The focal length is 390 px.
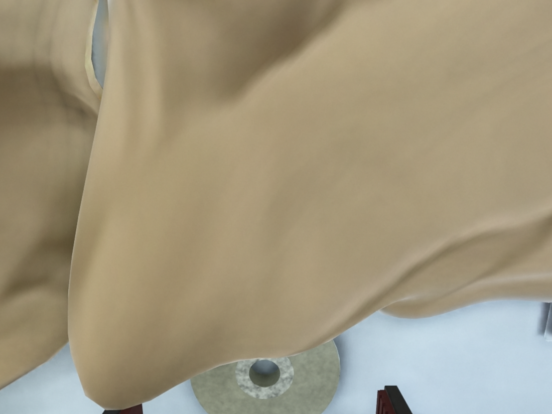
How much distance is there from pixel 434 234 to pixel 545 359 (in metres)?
0.111

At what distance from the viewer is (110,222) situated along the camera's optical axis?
95 millimetres

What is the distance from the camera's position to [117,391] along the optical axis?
0.085 metres

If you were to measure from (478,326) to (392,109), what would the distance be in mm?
116

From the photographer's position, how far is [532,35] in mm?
122

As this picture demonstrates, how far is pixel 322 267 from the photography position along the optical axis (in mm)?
115

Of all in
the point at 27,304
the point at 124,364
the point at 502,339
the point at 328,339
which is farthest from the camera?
the point at 502,339

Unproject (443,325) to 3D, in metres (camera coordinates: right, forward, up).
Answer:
(0.077, 0.177, -0.055)

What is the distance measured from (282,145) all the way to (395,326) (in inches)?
4.56

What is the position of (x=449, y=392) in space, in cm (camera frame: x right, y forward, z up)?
(8.4, 18.4, -9.0)

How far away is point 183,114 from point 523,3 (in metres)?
0.102

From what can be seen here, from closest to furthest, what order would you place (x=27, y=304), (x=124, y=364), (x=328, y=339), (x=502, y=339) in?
(x=124, y=364), (x=328, y=339), (x=27, y=304), (x=502, y=339)

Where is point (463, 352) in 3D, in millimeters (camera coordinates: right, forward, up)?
(88, 180, -69)

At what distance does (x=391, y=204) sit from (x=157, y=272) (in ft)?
0.253

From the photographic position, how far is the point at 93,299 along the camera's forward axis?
0.089 meters

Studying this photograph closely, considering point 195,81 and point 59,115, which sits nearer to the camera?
point 195,81

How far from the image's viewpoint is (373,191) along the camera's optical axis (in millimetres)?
125

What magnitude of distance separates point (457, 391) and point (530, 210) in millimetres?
106

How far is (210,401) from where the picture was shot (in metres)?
0.173

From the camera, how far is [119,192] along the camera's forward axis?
97 mm

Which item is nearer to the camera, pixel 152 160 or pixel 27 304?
pixel 152 160

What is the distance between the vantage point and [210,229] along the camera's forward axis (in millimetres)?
92
